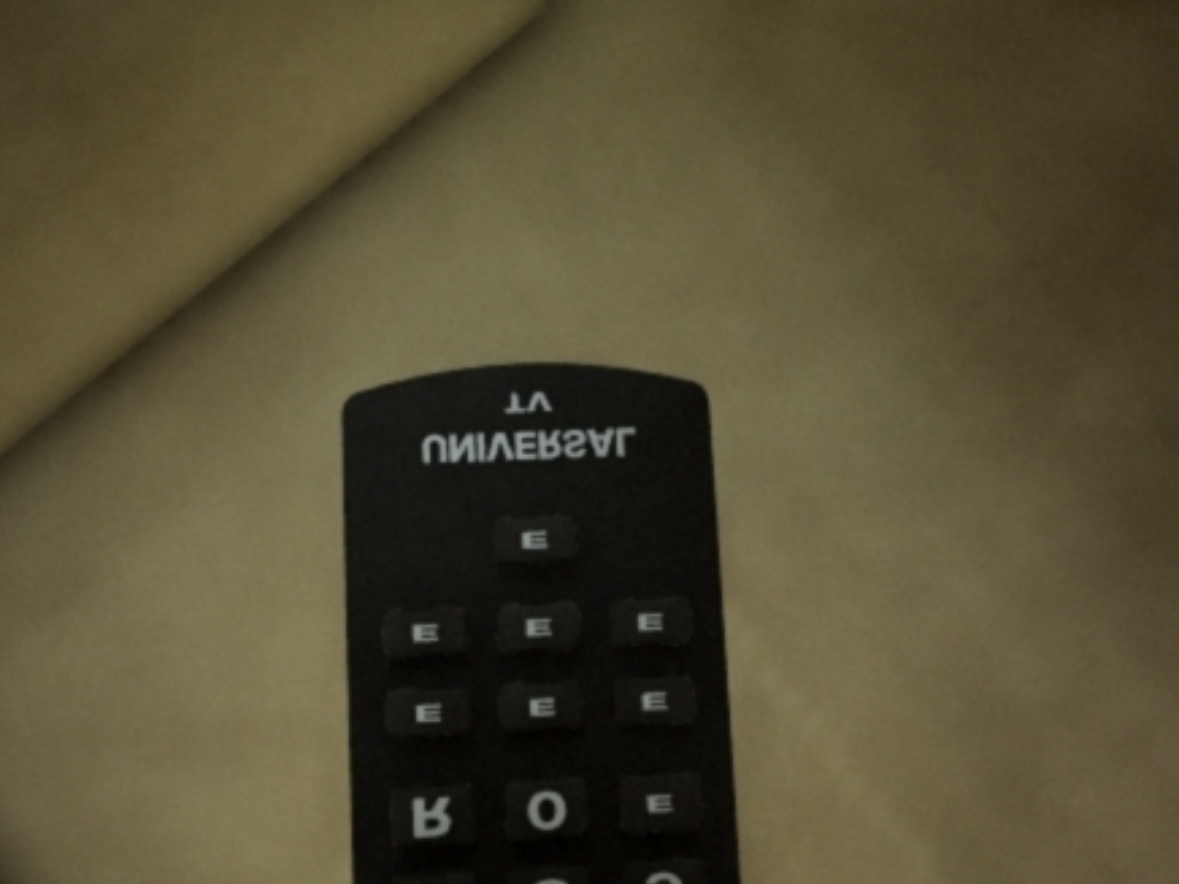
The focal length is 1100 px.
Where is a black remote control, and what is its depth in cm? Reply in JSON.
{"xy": [563, 855], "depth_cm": 13.6}
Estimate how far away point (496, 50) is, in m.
0.260
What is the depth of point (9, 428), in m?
0.254
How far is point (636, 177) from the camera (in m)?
0.259
